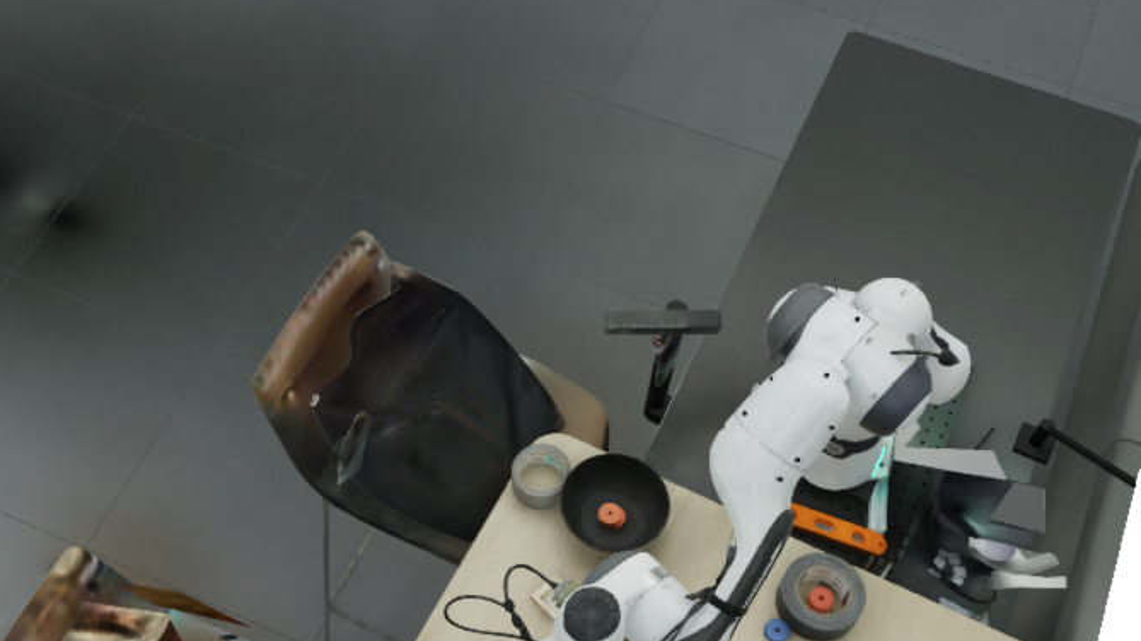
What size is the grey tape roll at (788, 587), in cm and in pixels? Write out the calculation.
Physical size ≈ 13.6 cm
Edge pixels: (800, 637), (840, 557)
Size in pixels = √((840 - 800)² + (637 - 557)²) = 89 px
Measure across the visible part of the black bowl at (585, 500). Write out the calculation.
Physical size ≈ 17.0 cm
Edge pixels: (559, 504), (669, 504)
Size in pixels = 669 - 559 = 110 px
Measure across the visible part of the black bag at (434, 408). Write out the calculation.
Physical size ≈ 37.5 cm
Edge pixels: (374, 499), (491, 324)
Size in pixels = √((491 - 374)² + (499 - 324)²) = 211 px
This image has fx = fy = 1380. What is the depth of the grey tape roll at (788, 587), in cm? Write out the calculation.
Depth = focal length × physical size / size in pixels = 1380 × 13.6 / 89 = 210.9 cm
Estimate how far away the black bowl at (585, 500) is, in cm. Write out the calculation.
Depth = focal length × physical size / size in pixels = 1380 × 17.0 / 110 = 213.3 cm
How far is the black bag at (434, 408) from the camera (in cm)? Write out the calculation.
Depth = focal length × physical size / size in pixels = 1380 × 37.5 / 211 = 245.3 cm
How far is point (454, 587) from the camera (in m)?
2.125
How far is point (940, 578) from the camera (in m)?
2.225
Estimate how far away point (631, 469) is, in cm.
218.2
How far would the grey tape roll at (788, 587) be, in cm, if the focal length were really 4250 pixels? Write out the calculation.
Depth = focal length × physical size / size in pixels = 4250 × 13.6 / 89 = 649.4 cm
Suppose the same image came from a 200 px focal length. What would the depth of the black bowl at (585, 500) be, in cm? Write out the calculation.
Depth = focal length × physical size / size in pixels = 200 × 17.0 / 110 = 30.9 cm
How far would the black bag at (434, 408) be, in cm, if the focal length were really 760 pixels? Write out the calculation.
Depth = focal length × physical size / size in pixels = 760 × 37.5 / 211 = 135.1 cm
